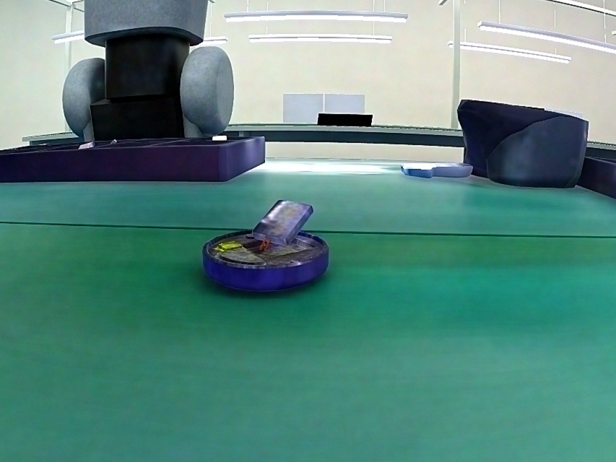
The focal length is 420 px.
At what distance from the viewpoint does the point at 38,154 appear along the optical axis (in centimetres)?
33.7

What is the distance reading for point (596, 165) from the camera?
1.023ft

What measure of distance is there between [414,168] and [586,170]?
0.547 ft

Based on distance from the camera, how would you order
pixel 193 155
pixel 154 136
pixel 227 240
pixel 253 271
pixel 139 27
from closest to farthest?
pixel 253 271 < pixel 227 240 < pixel 193 155 < pixel 139 27 < pixel 154 136

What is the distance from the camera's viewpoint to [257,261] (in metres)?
0.125

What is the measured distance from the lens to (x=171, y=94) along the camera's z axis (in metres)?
0.604

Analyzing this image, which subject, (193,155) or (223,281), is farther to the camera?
(193,155)

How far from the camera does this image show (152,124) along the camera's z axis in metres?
0.596

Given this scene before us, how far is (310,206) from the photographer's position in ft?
0.483

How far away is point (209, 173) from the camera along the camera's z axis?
32.1cm

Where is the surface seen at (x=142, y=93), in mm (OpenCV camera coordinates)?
(-249, -204, 580)

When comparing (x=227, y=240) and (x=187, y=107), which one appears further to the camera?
(x=187, y=107)

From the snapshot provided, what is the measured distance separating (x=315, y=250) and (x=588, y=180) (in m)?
0.321

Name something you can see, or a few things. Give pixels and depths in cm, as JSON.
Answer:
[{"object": "dark purple compartment tray", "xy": [117, 158], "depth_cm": 32.7}, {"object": "black pouch", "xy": [493, 136], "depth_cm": 32.6}]

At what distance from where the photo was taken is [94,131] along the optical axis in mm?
605

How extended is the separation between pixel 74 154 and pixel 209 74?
291 mm

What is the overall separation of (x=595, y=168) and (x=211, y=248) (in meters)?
0.342

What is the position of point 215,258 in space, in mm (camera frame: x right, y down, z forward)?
(-28, 8, 128)
